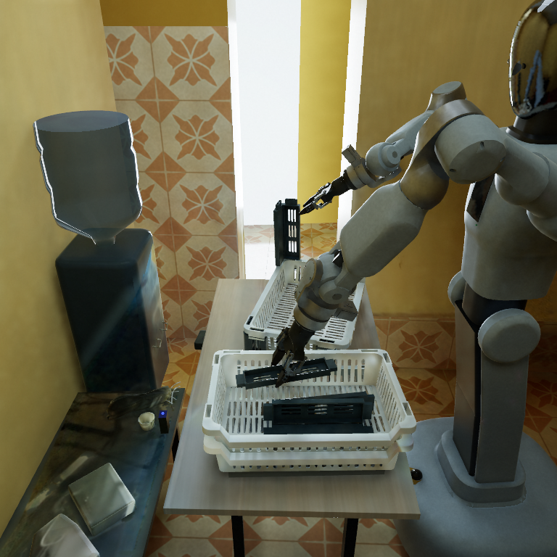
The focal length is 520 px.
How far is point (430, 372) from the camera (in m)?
2.504
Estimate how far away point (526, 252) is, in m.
1.150
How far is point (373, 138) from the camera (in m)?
1.987
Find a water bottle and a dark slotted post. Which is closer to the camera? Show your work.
Water bottle: at (93, 208), depth ≈ 147.7 cm
Dark slotted post: at (247, 377), depth ≈ 119.3 cm
Comparison: 119.3 < 147.7
Answer: dark slotted post
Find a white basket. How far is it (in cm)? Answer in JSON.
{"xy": [220, 397], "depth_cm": 115.0}
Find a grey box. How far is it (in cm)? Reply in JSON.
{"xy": [101, 502], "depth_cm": 138.2}
